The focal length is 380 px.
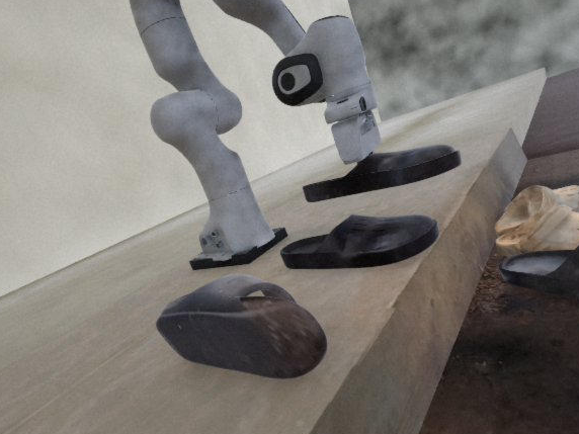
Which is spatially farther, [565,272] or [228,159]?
[228,159]

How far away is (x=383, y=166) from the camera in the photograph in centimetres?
67.7

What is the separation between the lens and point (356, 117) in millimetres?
674

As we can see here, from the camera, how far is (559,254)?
680mm

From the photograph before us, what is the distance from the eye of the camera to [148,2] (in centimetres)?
81.3

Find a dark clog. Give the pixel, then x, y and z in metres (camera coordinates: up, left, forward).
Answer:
[385,168], at (0.080, -0.160, 0.674)

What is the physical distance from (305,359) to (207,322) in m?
0.110

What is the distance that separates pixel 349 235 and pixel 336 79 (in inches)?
11.25

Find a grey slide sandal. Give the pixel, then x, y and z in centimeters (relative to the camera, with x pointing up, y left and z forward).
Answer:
(261, 326), at (-10.7, 2.9, 36.3)

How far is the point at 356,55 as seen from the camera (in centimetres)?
69.9

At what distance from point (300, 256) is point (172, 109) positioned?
39.9 centimetres

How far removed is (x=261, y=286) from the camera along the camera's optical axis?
1.289 feet

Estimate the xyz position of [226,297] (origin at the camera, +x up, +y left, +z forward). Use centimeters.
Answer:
(-8.4, 6.6, 38.3)

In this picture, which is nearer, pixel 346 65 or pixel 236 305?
pixel 236 305

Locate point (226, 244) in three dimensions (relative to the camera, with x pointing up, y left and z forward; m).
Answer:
(-0.069, 0.156, 0.908)

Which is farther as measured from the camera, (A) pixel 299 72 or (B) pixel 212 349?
(A) pixel 299 72

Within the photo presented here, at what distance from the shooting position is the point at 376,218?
66.6 centimetres

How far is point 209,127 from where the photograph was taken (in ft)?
2.761

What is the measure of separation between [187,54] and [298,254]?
0.501m
